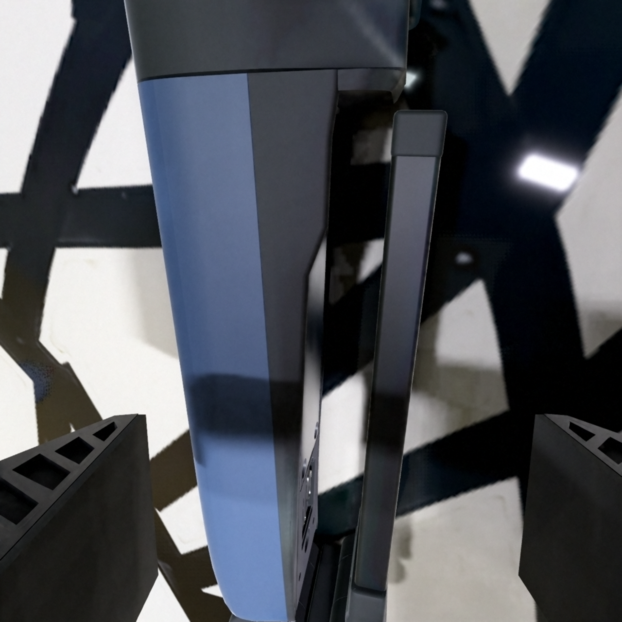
In this image, the depth of the spot at (158, 480) is roughly 6.0 inches.
Straight-line distance, the spot at (131, 350) to the work light at pixel (208, 99): 3.7 inches.
As for the spot at (131, 350) and the work light at pixel (208, 99), the farther away is the spot at (131, 350).
